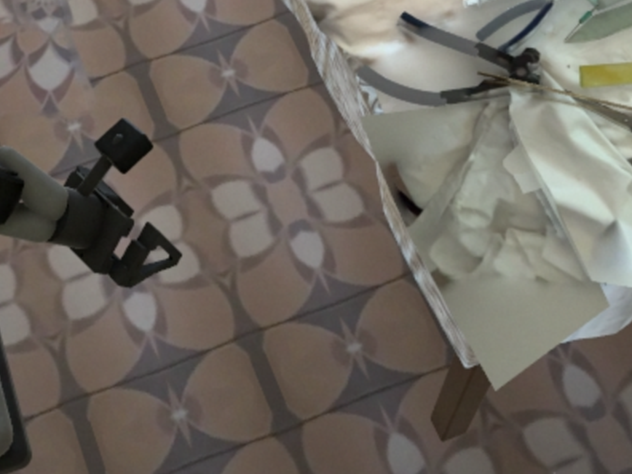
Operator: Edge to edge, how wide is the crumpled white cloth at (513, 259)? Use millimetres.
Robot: 250 mm.
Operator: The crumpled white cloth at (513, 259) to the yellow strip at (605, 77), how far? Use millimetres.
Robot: 262 mm.
